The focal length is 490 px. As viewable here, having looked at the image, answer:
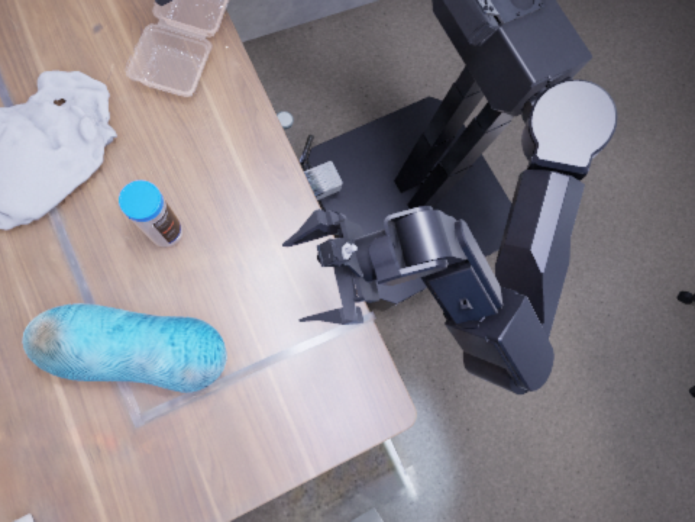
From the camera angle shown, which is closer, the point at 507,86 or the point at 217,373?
the point at 507,86

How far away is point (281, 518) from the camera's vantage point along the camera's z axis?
1.646 m

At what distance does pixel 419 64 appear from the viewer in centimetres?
210.5

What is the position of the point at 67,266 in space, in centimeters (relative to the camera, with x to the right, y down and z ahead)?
(-51.7, 0.9, 89.8)

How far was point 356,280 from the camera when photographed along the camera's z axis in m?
0.579

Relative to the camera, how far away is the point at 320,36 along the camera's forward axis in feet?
6.798

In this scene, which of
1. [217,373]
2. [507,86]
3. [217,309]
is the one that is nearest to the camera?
[507,86]

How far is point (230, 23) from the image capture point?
1052 mm

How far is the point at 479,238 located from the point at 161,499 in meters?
1.249

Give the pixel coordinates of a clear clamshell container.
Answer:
[159,65]

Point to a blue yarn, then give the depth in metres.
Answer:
(61, 344), 0.769 metres

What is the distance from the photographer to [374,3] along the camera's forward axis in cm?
214.3

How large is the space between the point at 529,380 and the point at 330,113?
5.019ft

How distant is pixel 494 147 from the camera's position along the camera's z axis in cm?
206.4

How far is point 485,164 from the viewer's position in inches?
69.07

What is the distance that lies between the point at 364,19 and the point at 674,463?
2.158 meters

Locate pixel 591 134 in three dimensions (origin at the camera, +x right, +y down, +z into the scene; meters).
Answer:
(0.352, -0.183, 0.713)

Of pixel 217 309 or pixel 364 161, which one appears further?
pixel 364 161

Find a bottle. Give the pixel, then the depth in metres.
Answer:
(164, 228), 0.832 metres

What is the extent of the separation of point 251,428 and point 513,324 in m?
0.499
